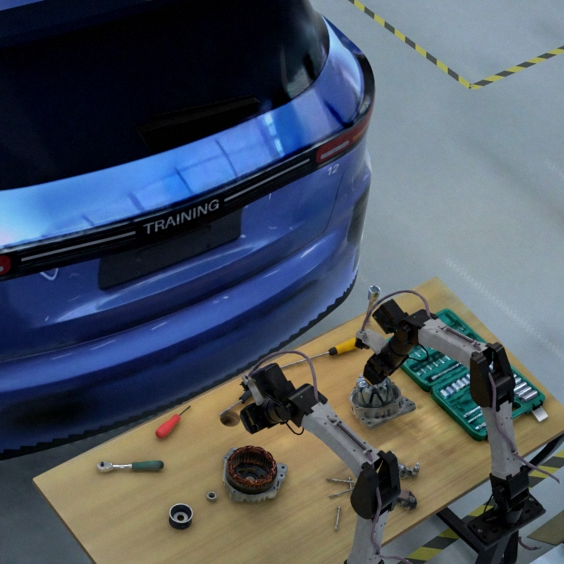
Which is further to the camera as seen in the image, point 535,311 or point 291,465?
point 535,311

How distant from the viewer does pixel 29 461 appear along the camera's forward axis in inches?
168.40

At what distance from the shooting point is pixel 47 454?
4306 millimetres

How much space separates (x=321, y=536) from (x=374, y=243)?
6.705 feet

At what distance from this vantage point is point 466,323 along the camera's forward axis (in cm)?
388.0

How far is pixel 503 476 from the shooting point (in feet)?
10.744

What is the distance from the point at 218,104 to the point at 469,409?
1.034m

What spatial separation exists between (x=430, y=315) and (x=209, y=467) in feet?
2.159

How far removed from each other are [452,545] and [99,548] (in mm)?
1413

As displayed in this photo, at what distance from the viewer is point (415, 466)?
3.442m

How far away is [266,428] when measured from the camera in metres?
3.521

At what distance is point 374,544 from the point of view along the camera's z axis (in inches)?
115.95

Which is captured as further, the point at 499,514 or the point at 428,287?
the point at 428,287

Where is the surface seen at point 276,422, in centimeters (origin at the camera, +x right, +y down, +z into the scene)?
(-1.3, 31.1, 307.1)

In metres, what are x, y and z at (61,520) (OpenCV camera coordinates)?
(-0.518, 0.561, 3.262)

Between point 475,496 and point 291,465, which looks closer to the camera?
point 291,465

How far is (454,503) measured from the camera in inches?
171.47
